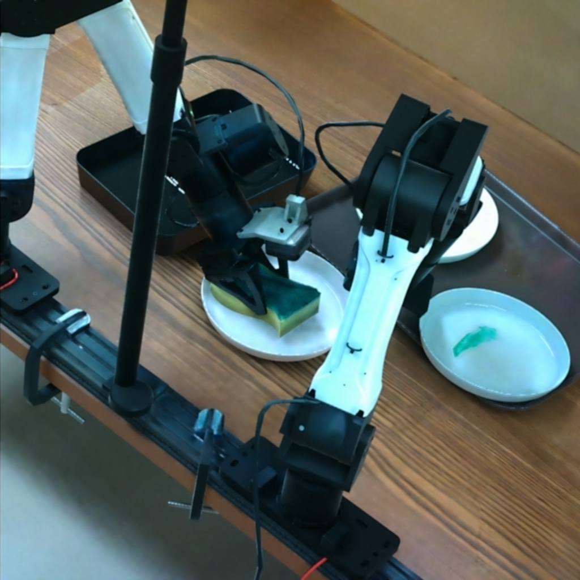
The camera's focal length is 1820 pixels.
| the dirty plate at pixel (x=464, y=323)–point (x=88, y=281) distance | 0.45 m |
| point (x=180, y=543) depth estimate | 2.82 m |
| distance camera to point (x=389, y=494) | 1.98 m |
